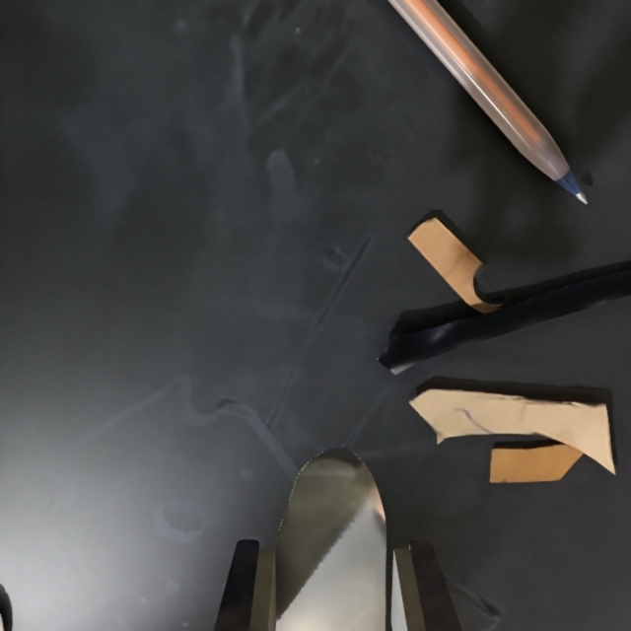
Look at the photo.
[INFO] jaw tip to the long beige offcut @ (593, 423) distance: 113 mm
[INFO] fingertips to the ballpoint pen @ (477, 85) along approach axis: 76 mm
[INFO] the tan notched scrap @ (461, 259) depth along approach from fingertips: 82 mm
